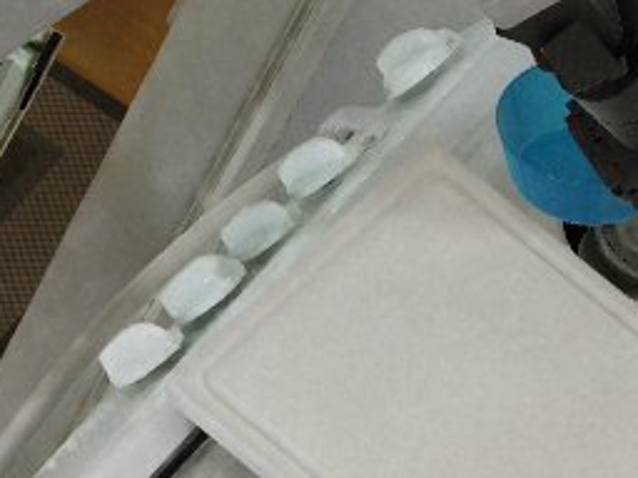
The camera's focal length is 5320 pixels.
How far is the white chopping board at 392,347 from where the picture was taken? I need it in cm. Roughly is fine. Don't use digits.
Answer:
Three hundred nine centimetres.
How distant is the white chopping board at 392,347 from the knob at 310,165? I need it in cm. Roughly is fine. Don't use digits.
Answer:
Twenty-three centimetres.
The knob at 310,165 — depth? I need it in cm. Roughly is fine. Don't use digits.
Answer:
Three hundred twenty-nine centimetres.
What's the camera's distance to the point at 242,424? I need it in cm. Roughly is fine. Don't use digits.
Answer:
Three hundred one centimetres.
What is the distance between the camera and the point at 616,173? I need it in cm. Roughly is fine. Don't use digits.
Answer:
Three hundred fifteen centimetres.
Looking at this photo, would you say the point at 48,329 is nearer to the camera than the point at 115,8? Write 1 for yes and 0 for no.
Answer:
1
